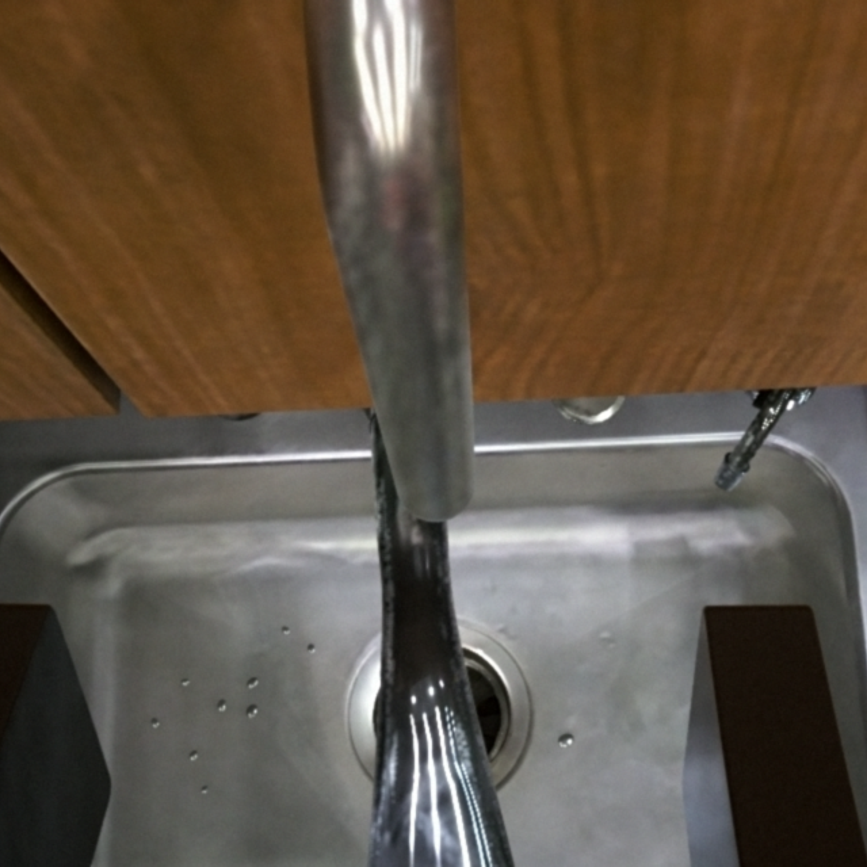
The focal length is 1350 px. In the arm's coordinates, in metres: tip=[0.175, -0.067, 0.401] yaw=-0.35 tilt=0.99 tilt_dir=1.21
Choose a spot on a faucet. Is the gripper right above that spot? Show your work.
Faucet: pixel (760, 432)
Spot straight below the gripper: (490, 811)
Offset right in the picture ≈ 0.103 m
Offset up in the picture ≈ 0.139 m
Picture right, in the arm's axes = (cos(yaw), sin(yaw)) = (cos(-0.35), sin(-0.35)) = (0.939, -0.343)
Picture up, in the arm's axes = (-sin(yaw), cos(yaw)) = (0.343, 0.939)
Move = offset right × picture right + offset up × picture up = 0.103 × (0.939, -0.343) + 0.139 × (0.343, 0.939) = (0.144, 0.095) m
Target = tip + move = (0.175, -0.067) + (0.144, 0.095) = (0.319, 0.028) m
Length of the move = √(0.144² + 0.095²) = 0.173 m
Lined up (within 0.02 m)? 0.173 ≥ 0.02, so no
